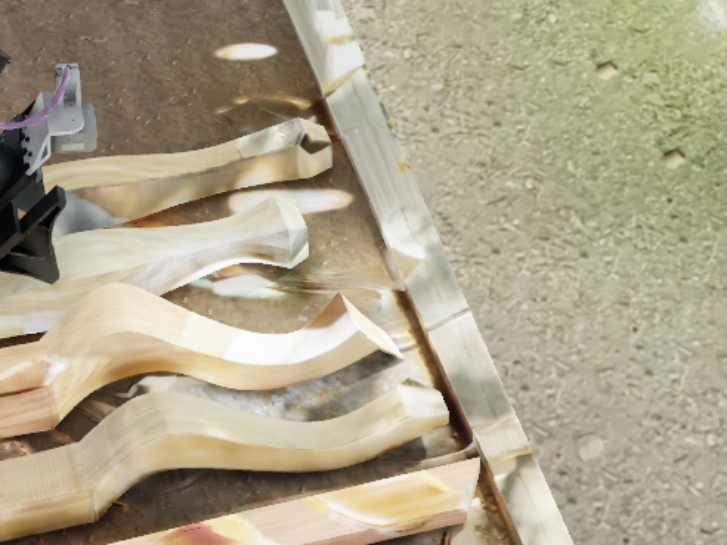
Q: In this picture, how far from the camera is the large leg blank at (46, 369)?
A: 2.34 m, roughly.
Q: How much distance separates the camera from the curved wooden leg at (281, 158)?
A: Its depth is about 2.58 m.
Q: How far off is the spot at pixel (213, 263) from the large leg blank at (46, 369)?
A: ~0.23 m
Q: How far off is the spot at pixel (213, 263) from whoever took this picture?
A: The spot at pixel (213, 263) sits about 2.49 m away.
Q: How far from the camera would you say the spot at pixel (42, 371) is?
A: 2.34 m or so.
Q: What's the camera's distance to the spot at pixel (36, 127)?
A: Close to 2.31 m.
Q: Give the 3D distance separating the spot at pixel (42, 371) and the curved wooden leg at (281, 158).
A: ~0.38 m
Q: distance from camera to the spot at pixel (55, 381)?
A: Estimated at 2.33 m.
